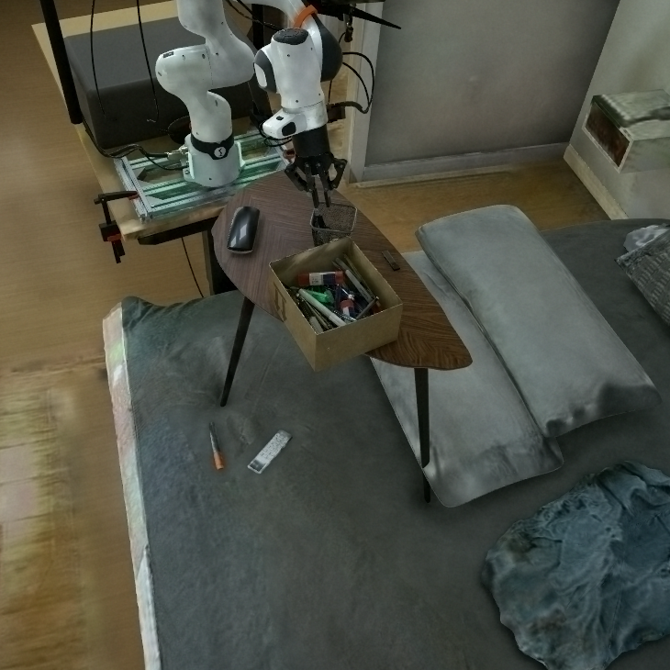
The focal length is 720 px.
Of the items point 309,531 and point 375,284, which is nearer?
point 375,284

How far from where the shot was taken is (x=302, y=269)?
1587mm

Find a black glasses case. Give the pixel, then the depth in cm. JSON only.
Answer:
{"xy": [240, 228], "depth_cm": 172.2}

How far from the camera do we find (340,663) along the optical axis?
1567 mm

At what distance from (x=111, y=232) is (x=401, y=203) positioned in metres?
1.615

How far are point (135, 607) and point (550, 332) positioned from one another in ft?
4.592

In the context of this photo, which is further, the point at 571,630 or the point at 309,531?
the point at 309,531

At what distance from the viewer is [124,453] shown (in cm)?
195.5

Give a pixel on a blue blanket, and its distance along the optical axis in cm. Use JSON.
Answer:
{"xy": [597, 563], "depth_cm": 169.3}

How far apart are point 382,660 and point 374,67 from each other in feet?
7.624

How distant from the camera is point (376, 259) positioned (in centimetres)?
171.1

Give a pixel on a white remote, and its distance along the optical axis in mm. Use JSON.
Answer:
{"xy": [262, 462], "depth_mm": 1871}

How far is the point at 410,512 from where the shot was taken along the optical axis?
1.805 m

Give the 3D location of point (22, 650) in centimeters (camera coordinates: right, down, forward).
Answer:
(-86.2, 87.0, 199.1)

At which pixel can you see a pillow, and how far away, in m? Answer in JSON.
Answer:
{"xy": [541, 295], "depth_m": 1.957}

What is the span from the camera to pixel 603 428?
197.9 centimetres

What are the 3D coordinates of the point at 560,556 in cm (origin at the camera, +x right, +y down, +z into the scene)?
(53.1, 52.2, 170.8)

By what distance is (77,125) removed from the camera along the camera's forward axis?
2.323 metres

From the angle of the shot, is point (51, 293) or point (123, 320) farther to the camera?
point (51, 293)

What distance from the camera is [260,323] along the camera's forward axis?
217.9 centimetres

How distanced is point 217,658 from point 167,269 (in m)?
1.777
